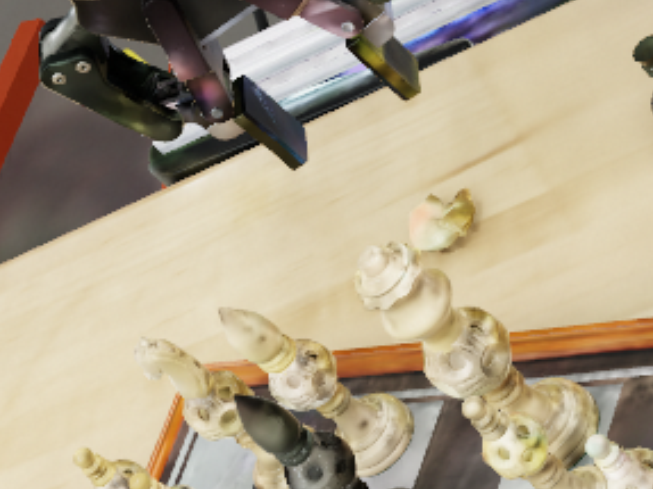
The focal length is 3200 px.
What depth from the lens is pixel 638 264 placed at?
1130 mm

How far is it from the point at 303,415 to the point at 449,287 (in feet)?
0.53

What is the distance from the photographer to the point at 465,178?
4.010 feet

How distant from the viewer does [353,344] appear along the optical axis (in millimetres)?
1206

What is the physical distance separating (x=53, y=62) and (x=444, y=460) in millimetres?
198

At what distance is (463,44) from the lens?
148.5cm

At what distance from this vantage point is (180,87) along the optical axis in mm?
1161

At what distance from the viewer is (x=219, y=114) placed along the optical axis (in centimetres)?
115.2

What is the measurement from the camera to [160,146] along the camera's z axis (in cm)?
158.6

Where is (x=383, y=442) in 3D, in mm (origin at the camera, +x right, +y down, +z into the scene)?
(20, 69, 1115)

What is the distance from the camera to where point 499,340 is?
1.03 metres

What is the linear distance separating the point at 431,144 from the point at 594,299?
0.14 m

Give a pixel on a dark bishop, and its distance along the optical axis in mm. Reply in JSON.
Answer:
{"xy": [333, 460], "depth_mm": 1057}

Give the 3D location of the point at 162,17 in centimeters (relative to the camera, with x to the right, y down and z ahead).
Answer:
(-5.7, -7.9, 111.3)

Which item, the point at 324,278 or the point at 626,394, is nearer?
the point at 626,394

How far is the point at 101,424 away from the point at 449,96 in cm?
19.1
